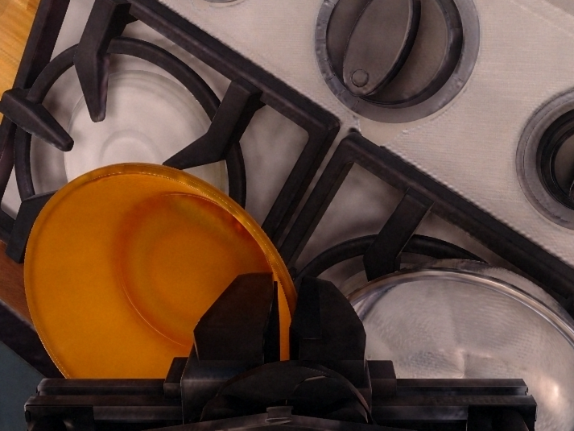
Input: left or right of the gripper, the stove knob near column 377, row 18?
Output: right
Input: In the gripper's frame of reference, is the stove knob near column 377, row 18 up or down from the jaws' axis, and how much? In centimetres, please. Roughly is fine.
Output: 7 centimeters up
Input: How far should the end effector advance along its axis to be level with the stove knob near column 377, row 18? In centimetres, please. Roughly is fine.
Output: around 6 centimeters
